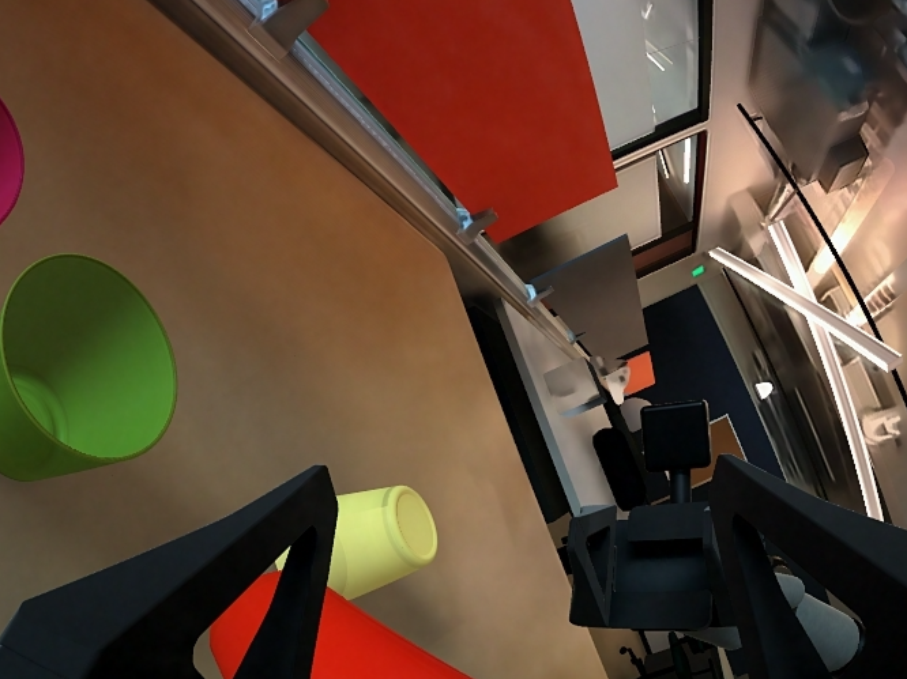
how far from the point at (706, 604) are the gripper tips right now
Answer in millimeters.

173 mm.

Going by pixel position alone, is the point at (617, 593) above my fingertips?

No.

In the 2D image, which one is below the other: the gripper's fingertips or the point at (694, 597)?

The point at (694, 597).

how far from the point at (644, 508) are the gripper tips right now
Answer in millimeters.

177 mm.

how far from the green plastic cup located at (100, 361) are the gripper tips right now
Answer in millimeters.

192 mm.

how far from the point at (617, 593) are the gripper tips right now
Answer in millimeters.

172 mm.

